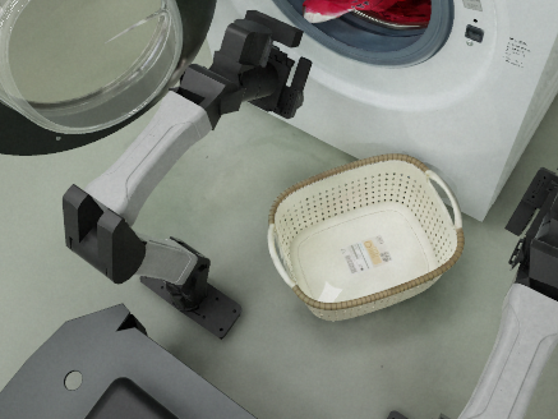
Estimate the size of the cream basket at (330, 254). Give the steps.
Actual span ≈ 31.9 cm
Edges: (275, 265), (459, 204)
Span in pixels = √((459 - 275)² + (265 - 204)²) = 194 px
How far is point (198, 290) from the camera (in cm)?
111.3
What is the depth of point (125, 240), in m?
0.820
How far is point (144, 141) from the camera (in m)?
0.845
